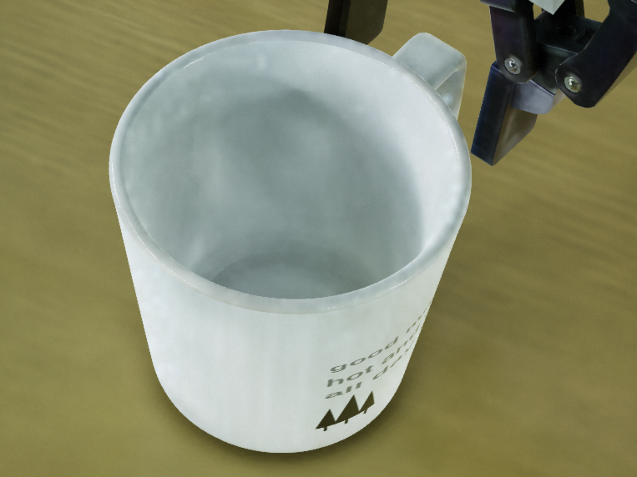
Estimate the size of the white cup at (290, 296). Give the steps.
Physical span ≈ 11.8 cm
Opposite edges: (290, 30), (290, 452)
Span in pixels = 452 − 30 = 422 px
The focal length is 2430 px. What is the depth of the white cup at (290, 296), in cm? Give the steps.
Distance = focal length × physical span ÷ span in pixels = 2430 × 11.8 ÷ 422 = 67.9 cm
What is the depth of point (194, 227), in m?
0.702
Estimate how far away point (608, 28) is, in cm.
61.8
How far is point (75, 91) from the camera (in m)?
0.773
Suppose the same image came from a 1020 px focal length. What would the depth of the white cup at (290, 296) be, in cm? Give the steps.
Distance = focal length × physical span ÷ span in pixels = 1020 × 11.8 ÷ 422 = 28.5 cm
